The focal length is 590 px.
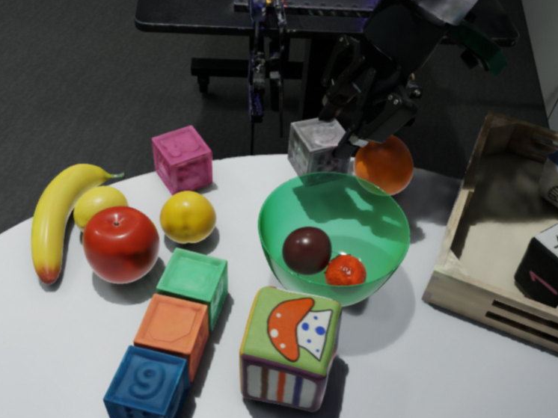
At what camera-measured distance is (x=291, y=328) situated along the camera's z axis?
19.85 inches

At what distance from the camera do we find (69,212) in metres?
0.665

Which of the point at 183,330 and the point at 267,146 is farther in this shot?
the point at 267,146

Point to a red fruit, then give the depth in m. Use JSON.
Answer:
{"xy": [114, 233], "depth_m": 0.576}

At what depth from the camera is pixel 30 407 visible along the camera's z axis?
0.526m

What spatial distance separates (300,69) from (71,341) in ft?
5.252

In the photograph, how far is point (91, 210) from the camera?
2.057 ft

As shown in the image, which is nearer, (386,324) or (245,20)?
(386,324)

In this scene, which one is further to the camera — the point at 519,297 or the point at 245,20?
the point at 245,20

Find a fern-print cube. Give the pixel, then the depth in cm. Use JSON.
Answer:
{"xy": [556, 274], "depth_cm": 58.8}

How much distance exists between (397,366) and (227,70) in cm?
158.8

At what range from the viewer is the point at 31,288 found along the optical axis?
2.012ft

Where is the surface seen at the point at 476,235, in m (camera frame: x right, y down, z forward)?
(0.235, 0.031, 0.698)

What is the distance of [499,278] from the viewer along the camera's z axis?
0.655 metres

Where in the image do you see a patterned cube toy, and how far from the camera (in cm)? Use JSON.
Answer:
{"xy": [289, 342], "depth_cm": 49.5}

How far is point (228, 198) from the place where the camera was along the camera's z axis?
720mm

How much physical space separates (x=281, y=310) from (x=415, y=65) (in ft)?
0.926

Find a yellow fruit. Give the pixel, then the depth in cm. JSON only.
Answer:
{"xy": [199, 214], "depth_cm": 63.5}

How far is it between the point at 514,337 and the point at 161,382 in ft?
1.198

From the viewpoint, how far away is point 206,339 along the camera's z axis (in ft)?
1.908

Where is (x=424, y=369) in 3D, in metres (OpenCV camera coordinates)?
(0.144, 0.159, 0.576)
